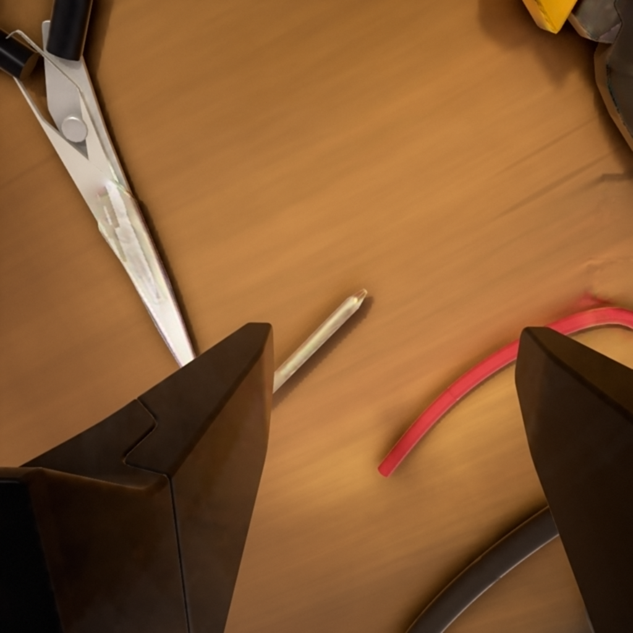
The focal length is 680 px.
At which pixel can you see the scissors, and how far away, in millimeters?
[104, 196], 173 millimeters

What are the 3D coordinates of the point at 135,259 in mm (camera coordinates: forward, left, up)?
(181, 48, 15)

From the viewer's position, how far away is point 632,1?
14.0 cm

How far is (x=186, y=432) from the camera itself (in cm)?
7.2

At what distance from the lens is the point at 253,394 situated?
94mm

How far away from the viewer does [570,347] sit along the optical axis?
0.324 ft

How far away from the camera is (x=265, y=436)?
0.103 meters

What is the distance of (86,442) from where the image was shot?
0.227ft

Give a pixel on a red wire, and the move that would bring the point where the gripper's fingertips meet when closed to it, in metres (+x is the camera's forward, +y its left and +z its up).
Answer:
[473, 374], offset (0.079, -0.031, -0.010)

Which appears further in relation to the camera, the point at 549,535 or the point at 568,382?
the point at 549,535

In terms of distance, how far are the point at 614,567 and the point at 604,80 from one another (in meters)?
0.109

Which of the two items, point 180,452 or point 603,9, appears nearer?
point 180,452

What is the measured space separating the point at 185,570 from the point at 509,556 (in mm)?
174

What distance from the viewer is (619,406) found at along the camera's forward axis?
0.259ft

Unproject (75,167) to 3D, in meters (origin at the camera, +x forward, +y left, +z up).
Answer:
(0.170, 0.060, 0.037)

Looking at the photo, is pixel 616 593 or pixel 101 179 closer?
pixel 616 593

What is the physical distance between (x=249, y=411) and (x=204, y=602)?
0.025m

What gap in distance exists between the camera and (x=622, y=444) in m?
0.078

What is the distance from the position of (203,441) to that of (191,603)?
0.056 feet

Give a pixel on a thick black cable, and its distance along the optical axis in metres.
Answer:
[442,604], 0.230 metres
